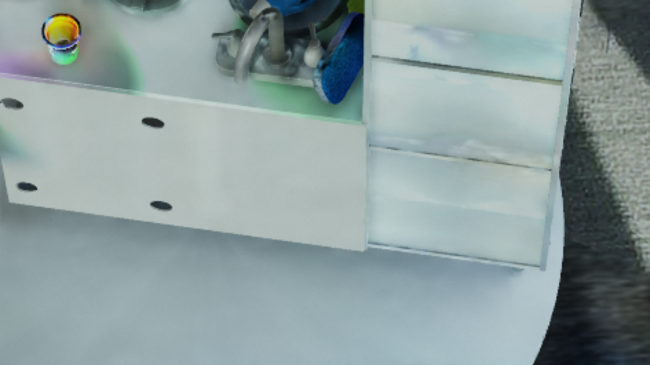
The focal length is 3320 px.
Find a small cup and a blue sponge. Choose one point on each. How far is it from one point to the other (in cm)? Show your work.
Small cup: at (65, 42), depth ~ 430.6 cm
Blue sponge: at (346, 58), depth ~ 423.2 cm
Offset across the image ~ 36.2 cm
Depth offset = 430.6 - 423.2 = 7.4 cm
Total distance = sqrt(offset across the image**2 + depth offset**2) = sqrt(36.2**2 + 7.4**2) = 36.9 cm
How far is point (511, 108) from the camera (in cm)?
416.4
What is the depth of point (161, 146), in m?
4.392
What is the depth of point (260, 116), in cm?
427.0
